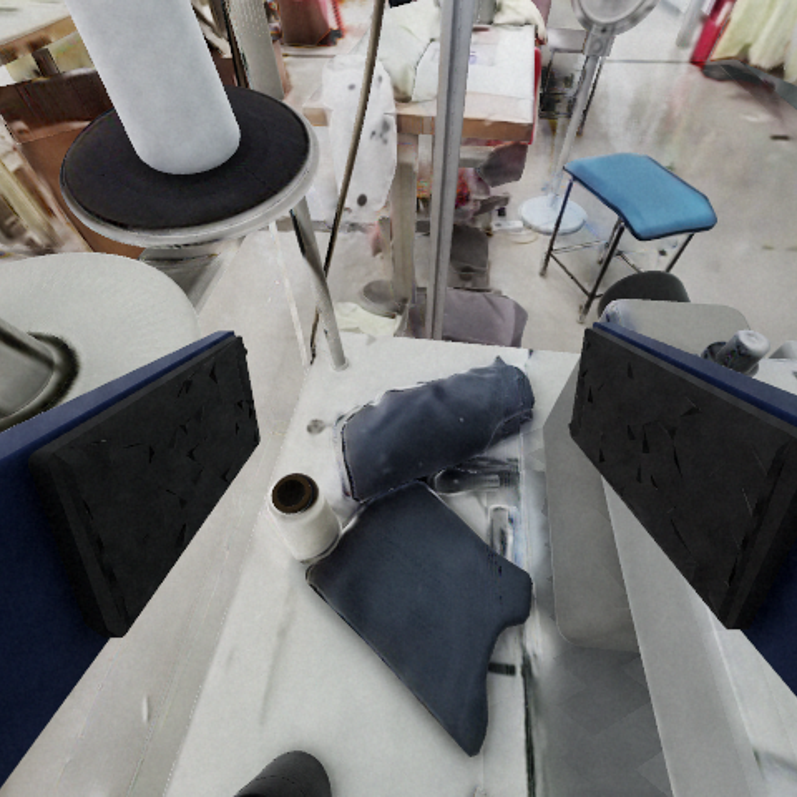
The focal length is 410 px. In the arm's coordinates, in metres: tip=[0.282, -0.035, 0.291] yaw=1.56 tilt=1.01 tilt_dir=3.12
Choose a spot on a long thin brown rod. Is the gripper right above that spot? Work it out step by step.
Long thin brown rod: pixel (369, 67)
Spot straight below the gripper: (405, 607)
Error right in the image ≈ -0.023 m
Error up in the image ≈ 0.262 m
Image right, in the arm's axes = (cos(yaw), sin(yaw)) = (cos(1.56), sin(1.56)) = (0.011, 1.000)
Image up, in the arm's axes = (-sin(yaw), cos(yaw)) = (-1.000, 0.011)
Move = error right * image right + error up * image up = -0.023 * (0.011, 1.000) + 0.262 * (-1.000, 0.011) = (-0.262, -0.020) m
Goal = tip + move = (0.282, -0.035) + (-0.262, -0.020) = (0.020, -0.055) m
Distance to move = sqrt((-0.262)^2 + (-0.020)^2) = 0.263 m
Lined up (within 0.02 m)? 0.263 >= 0.02, so no
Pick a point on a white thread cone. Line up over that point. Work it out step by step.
White thread cone: pixel (171, 83)
Spot straight below the gripper: (405, 607)
Error right in the image ≈ -0.094 m
Error up in the image ≈ 0.140 m
Image right, in the arm's axes = (cos(yaw), sin(yaw)) = (cos(1.56), sin(1.56)) = (0.011, 1.000)
Image up, in the arm's axes = (-sin(yaw), cos(yaw)) = (-1.000, 0.011)
Move = error right * image right + error up * image up = -0.094 * (0.011, 1.000) + 0.140 * (-1.000, 0.011) = (-0.141, -0.092) m
Goal = tip + move = (0.282, -0.035) + (-0.141, -0.092) = (0.141, -0.127) m
Distance to move = sqrt((-0.141)^2 + (-0.092)^2) = 0.168 m
Lined up before moving (within 0.02 m)? 0.168 >= 0.02, so no
